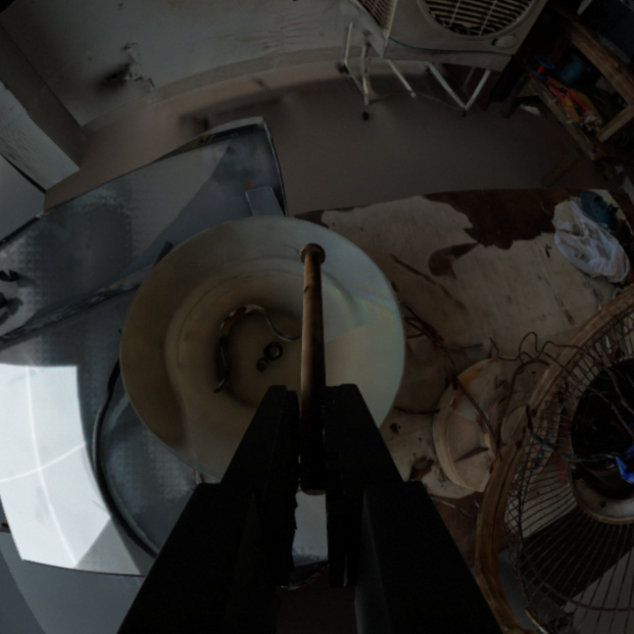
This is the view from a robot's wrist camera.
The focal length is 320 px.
- Which has the larger distance to the camera, the long brown bolt at 312,457 or the white cloth rag at 601,259?
- It would be the white cloth rag.
- Let me check the distance from the long brown bolt at 312,457 to the white cloth rag at 601,259.
- Around 69.6 cm.
- What's the range from the camera to the silver metal tray at 252,181?
- It's roughly 26.4 cm from the lens.
- Is the surface at 113,314 farther from the camera than the dark cable at 100,416? Answer yes or no.
- yes
- Hey, which is nearer the camera, the surface at 142,474 or the surface at 581,417?
- The surface at 581,417.
- Quick one: depth of the surface at 36,551?
- Approximately 18.6 cm.
